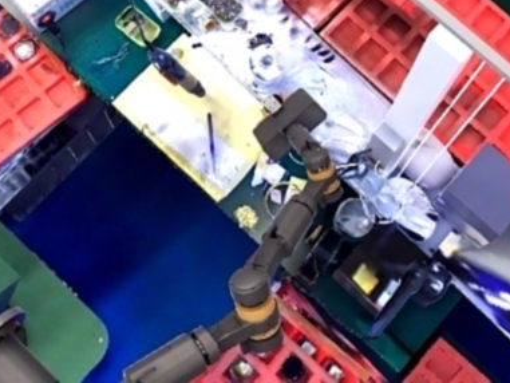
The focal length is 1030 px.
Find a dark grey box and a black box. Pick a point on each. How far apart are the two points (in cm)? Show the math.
Dark grey box: pixel (485, 177), depth ≈ 197.4 cm
Black box: pixel (370, 277), depth ≈ 208.3 cm
Gap across the image ≈ 30.1 cm
Depth gap = 208.3 - 197.4 = 10.9 cm
Distance = √(gap across the image² + depth gap²) = √(30.1² + 10.9²) = 32.0 cm
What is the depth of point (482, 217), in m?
1.950
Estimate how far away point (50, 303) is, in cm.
256.9
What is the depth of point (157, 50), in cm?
207.5
